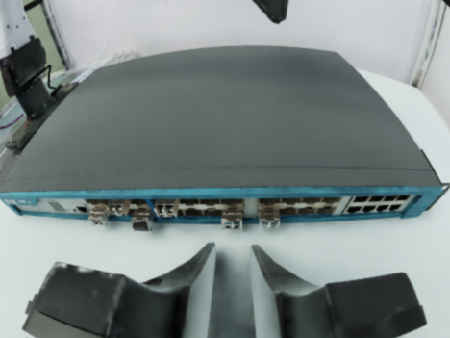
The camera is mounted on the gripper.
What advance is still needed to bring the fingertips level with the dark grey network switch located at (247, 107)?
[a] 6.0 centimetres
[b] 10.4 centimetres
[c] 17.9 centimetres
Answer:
b
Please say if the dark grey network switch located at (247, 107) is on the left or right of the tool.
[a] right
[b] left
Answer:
a
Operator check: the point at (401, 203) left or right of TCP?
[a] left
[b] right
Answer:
b
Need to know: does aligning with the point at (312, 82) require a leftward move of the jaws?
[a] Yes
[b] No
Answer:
b
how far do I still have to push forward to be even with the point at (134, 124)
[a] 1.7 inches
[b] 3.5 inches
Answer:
b
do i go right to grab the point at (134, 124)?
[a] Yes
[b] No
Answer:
b
